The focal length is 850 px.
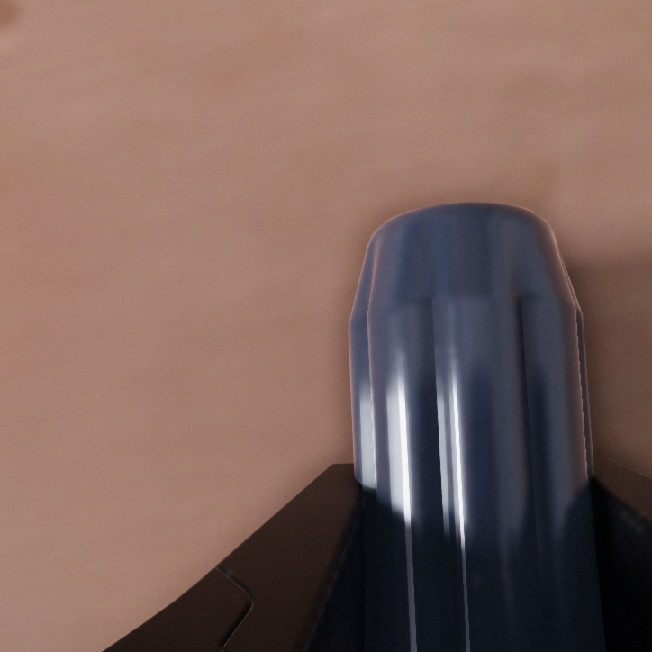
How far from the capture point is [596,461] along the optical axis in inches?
3.99

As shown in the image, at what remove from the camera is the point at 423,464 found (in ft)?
0.291

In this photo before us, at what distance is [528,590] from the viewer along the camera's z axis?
3.31 inches

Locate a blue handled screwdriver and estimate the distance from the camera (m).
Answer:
(448,467), 0.088 m

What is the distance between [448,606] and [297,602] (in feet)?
0.083

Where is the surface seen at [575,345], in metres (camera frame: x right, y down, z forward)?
(0.028, 0.002, 0.093)

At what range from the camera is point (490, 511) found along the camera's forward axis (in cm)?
8.5

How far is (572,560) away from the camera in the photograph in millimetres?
87

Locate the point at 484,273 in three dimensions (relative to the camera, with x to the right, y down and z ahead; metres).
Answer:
(0.017, -0.006, 0.091)

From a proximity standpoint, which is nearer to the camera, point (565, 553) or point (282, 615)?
point (282, 615)

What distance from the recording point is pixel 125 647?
0.060m

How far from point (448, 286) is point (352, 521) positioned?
2.7 cm

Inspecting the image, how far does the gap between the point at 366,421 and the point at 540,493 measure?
0.070ft

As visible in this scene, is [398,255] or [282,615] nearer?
[282,615]

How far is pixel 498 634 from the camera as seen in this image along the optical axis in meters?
0.083

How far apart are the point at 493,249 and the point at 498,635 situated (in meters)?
0.040

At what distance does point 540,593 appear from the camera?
8.6cm
